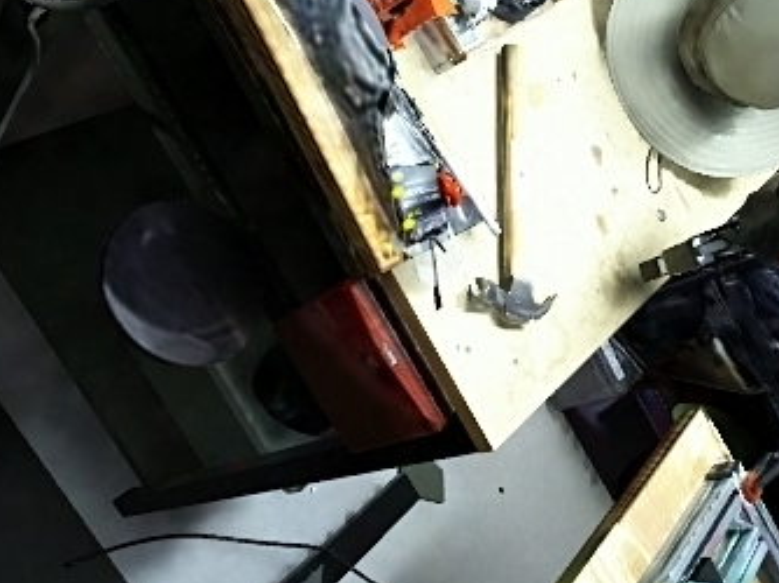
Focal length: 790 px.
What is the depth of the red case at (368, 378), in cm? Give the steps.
Real span ≈ 15.2 cm
Endpoints: (317, 297), (407, 440)
Apparent span = √((407 − 317)² + (440 − 297)²) = 169 px
Depth = focal length × real span ÷ apparent span = 790 × 15.2 ÷ 169 = 71.1 cm
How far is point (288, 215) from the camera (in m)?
0.811
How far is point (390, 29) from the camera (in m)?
0.642
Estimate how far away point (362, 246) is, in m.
0.622
